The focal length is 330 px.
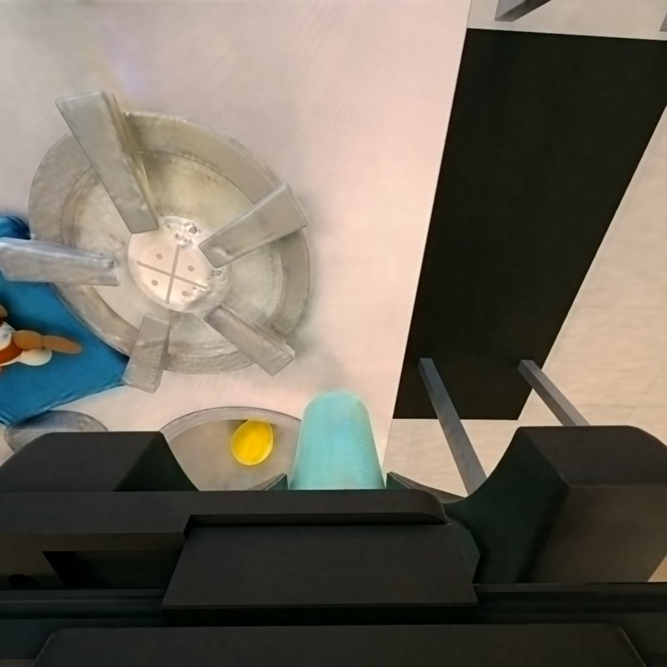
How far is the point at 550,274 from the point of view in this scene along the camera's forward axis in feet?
2.342

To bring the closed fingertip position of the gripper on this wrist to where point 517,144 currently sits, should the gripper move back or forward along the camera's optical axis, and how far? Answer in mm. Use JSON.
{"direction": "forward", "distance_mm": 429}

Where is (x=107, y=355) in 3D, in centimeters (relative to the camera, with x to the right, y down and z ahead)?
(-13.0, 1.3, 18.9)

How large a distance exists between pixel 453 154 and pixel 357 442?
60.5 cm

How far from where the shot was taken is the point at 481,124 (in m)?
0.564

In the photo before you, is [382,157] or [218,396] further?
[218,396]

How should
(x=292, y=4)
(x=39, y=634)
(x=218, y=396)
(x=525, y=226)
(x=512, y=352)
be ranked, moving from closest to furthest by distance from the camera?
1. (x=39, y=634)
2. (x=292, y=4)
3. (x=218, y=396)
4. (x=525, y=226)
5. (x=512, y=352)

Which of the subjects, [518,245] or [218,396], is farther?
[518,245]

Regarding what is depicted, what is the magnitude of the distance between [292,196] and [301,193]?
24 millimetres

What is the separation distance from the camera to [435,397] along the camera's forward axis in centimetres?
70.8

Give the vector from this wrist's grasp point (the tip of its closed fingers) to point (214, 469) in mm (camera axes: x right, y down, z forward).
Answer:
(-114, 62, 162)

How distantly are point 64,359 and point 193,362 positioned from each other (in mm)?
75

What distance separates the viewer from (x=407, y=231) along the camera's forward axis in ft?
0.539

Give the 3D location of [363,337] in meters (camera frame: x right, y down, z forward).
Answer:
(0.018, 0.002, 0.197)

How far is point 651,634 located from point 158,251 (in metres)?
0.177

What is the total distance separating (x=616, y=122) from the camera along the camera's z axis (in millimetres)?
567

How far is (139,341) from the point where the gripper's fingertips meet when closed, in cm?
11.9

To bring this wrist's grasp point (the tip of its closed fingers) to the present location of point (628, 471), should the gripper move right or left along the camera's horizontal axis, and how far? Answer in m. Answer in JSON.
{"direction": "right", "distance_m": 0.037}

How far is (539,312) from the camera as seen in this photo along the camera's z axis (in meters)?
0.764

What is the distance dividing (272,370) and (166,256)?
0.075 m

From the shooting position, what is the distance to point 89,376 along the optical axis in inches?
7.76

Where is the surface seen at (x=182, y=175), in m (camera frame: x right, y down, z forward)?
(-0.067, -0.071, 0.147)

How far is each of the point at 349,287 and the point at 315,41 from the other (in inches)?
4.05

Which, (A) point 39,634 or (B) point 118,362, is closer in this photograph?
(A) point 39,634

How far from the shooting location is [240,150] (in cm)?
13.5

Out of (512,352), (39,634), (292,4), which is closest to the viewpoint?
(39,634)

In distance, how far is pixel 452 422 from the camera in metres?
0.644
